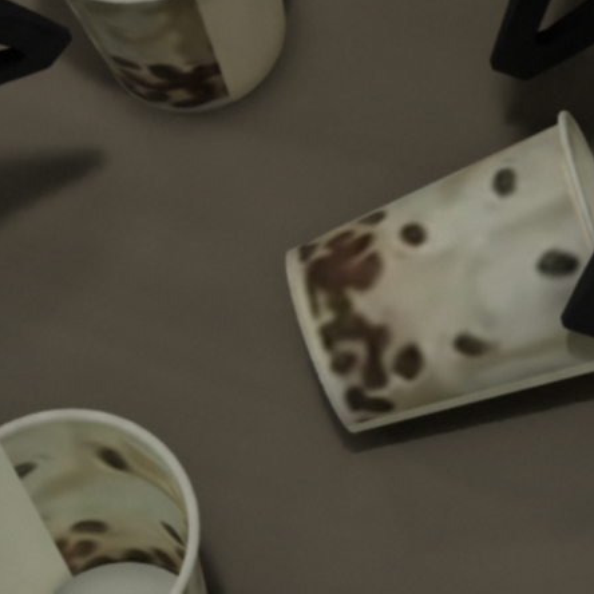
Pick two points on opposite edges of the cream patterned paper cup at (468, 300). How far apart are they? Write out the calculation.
Real size ≈ 6.4 cm
Endpoints: (430, 184), (499, 395)
Size in the image = √((499 − 430)² + (395 − 184)²) = 222 px
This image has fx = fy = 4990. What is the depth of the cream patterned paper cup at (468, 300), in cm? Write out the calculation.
Distance = focal length × real size / size in the image = 4990 × 6.4 / 222 = 143.9 cm
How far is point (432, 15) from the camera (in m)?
1.534
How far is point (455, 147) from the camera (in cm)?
151.1
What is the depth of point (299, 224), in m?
1.506
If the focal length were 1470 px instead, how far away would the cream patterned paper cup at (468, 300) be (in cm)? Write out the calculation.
Distance = focal length × real size / size in the image = 1470 × 6.4 / 222 = 42.4 cm
